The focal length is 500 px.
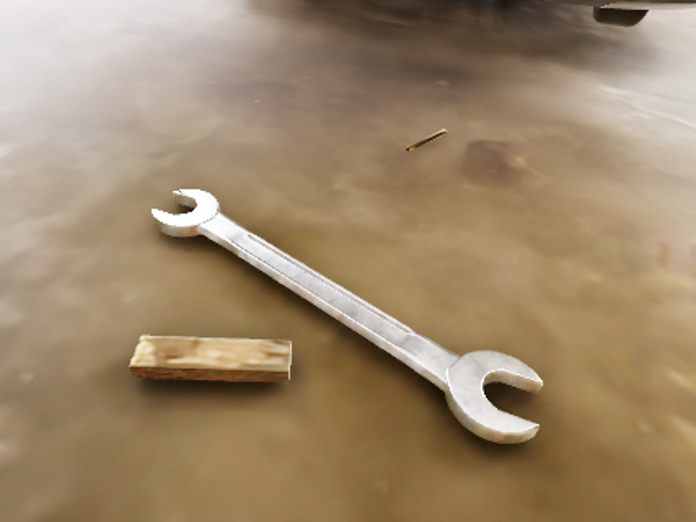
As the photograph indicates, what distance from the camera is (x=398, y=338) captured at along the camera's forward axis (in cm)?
19.9

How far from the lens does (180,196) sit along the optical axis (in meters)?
0.259

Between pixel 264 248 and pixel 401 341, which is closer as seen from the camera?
pixel 401 341

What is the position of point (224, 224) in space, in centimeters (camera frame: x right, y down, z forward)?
(-6.1, -1.8, 24.4)

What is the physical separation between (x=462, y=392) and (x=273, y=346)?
71 millimetres

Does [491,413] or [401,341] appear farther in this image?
[401,341]

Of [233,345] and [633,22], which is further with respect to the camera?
[633,22]

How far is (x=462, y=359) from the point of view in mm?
191

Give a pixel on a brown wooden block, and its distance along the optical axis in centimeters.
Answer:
[168, 351], 18.1 centimeters

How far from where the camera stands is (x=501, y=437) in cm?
17.0

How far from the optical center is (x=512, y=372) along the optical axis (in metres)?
0.188

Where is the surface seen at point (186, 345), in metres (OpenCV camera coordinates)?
(-0.060, 0.031, 0.184)

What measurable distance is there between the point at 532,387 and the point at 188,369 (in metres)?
0.126

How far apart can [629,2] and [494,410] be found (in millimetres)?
412

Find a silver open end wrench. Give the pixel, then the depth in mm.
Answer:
[382,328], 202 mm

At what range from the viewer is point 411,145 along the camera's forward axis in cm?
32.9

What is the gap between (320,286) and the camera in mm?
218

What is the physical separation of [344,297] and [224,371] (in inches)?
2.40

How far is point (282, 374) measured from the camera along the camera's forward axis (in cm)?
18.0
